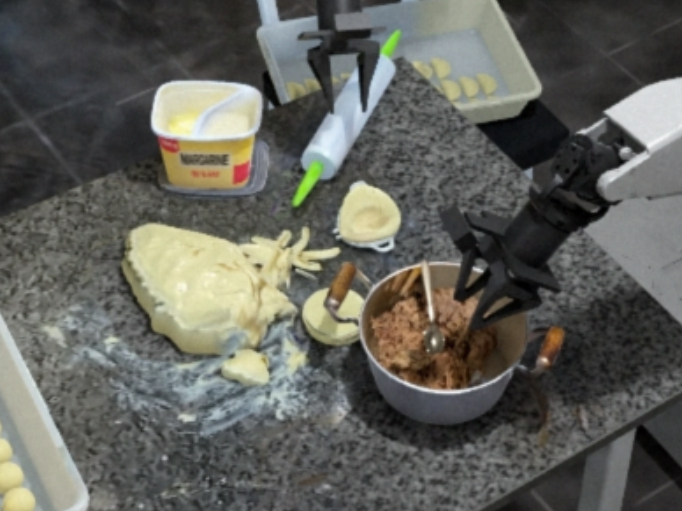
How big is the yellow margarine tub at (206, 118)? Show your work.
Physical span ~ 13.4 cm
Edge pixels: (206, 81), (206, 187)
Span in the image = 187 - 81 = 106 px
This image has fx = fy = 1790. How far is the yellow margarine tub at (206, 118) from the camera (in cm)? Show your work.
Distance = focal length * physical span / span in the image = 1790 * 13.4 / 106 = 226.3 cm
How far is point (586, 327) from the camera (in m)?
2.08
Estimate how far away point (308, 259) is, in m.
2.15
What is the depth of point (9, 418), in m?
1.96
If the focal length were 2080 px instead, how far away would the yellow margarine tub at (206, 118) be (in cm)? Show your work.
Distance = focal length * physical span / span in the image = 2080 * 13.4 / 106 = 262.9 cm
